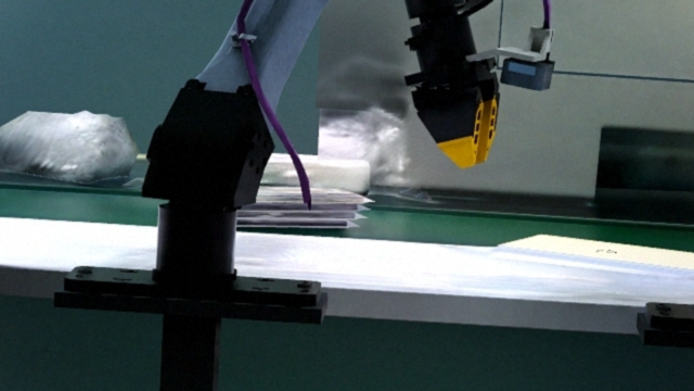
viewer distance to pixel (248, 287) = 1.85 m.
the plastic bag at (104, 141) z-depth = 2.64 m.
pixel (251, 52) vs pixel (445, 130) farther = Pixel (445, 130).
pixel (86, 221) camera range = 2.33 m.
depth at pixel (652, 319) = 1.83 m.
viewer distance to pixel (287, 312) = 1.83 m.
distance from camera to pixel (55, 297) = 1.84 m.
